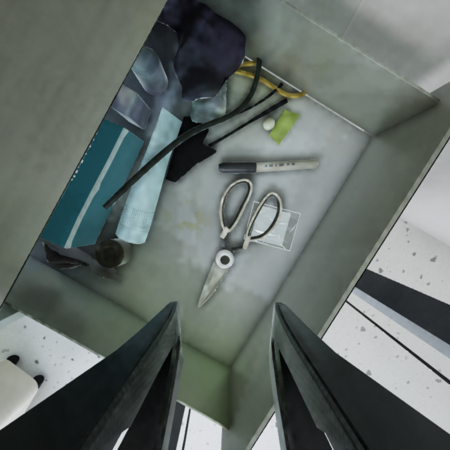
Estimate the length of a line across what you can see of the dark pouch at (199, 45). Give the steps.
Physical size ≈ 7.9 cm
Edges: (175, 53), (242, 32)
Size in the image = √((242 − 175)² + (53 − 32)²) = 70 px
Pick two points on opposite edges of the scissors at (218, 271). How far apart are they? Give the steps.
Physical size ≈ 7.1 cm
Edges: (207, 299), (228, 250)
Size in the image = √((228 − 207)² + (299 − 250)²) = 53 px
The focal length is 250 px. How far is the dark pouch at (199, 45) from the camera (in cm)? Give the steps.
Distance = focal length × physical size ÷ size in the image = 250 × 7.9 ÷ 70 = 28.2 cm
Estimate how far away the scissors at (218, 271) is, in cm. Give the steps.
Distance = focal length × physical size ÷ size in the image = 250 × 7.1 ÷ 53 = 33.5 cm
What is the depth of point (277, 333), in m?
0.08
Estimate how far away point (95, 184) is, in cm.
27.7
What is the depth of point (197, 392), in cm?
27.3
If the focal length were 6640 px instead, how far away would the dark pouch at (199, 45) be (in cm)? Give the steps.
Distance = focal length × physical size ÷ size in the image = 6640 × 7.9 ÷ 70 = 749.4 cm
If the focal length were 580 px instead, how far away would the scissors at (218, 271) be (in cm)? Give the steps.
Distance = focal length × physical size ÷ size in the image = 580 × 7.1 ÷ 53 = 77.7 cm
